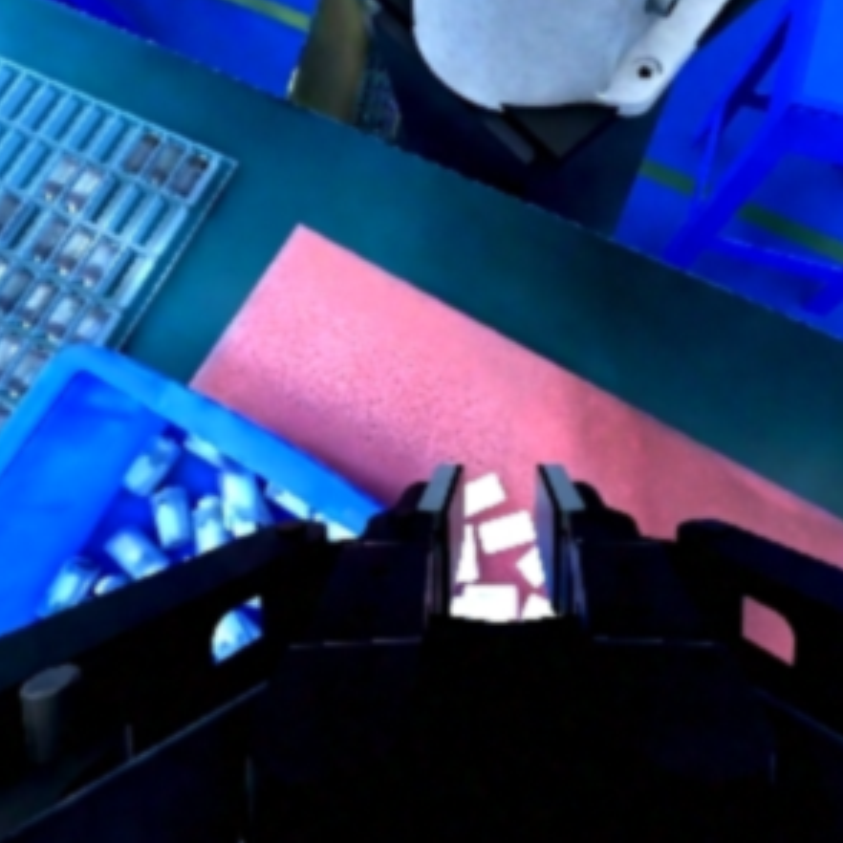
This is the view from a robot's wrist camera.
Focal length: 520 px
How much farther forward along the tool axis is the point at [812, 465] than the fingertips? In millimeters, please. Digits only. 121
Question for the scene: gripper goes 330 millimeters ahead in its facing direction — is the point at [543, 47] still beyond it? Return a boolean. false
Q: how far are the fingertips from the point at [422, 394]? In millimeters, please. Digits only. 142
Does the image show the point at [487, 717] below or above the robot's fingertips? below
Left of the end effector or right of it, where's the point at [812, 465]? right
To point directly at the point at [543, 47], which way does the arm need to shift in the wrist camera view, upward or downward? up
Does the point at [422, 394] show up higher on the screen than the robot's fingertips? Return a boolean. true
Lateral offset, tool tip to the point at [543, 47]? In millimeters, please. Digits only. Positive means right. 23
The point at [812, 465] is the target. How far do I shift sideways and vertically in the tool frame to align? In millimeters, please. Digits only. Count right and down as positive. [155, 23]
